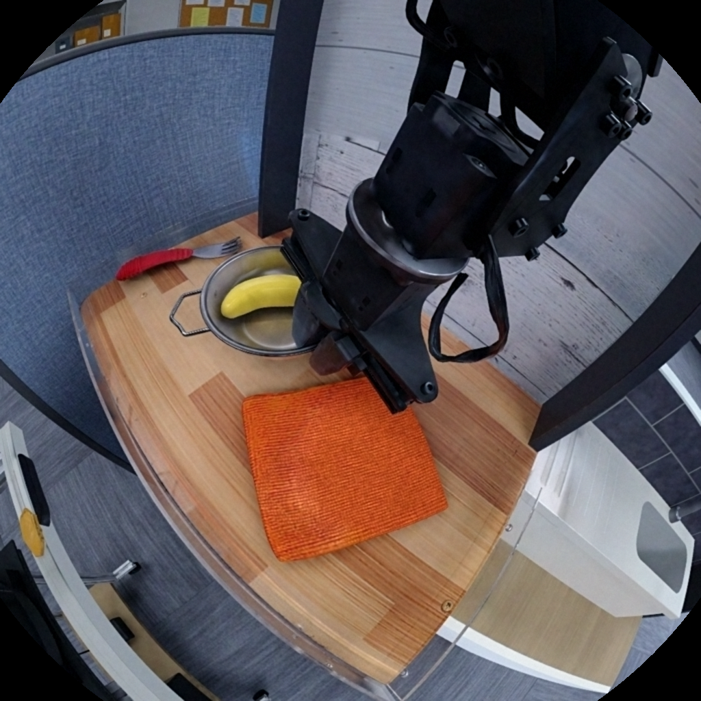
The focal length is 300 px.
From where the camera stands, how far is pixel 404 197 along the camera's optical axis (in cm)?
6.4

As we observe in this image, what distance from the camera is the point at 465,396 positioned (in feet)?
0.72

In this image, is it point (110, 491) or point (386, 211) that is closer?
point (386, 211)

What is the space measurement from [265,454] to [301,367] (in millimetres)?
71

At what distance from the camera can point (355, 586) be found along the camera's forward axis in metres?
0.13

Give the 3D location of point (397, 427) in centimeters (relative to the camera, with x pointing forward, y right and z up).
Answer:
(18.8, 3.1, -5.0)

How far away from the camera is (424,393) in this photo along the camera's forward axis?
108 mm

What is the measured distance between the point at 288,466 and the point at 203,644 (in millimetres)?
742

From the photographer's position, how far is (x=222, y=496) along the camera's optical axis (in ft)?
0.48

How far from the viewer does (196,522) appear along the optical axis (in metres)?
0.13

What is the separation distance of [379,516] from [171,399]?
155 millimetres

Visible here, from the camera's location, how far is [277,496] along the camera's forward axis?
5.85 inches

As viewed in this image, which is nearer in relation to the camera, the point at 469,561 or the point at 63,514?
the point at 469,561

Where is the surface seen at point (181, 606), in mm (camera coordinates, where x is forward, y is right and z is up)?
(437, -407, -617)

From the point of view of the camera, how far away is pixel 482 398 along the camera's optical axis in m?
0.22

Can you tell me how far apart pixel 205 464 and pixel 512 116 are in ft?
0.67

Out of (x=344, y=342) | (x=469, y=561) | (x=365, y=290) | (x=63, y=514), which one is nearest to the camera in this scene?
(x=365, y=290)
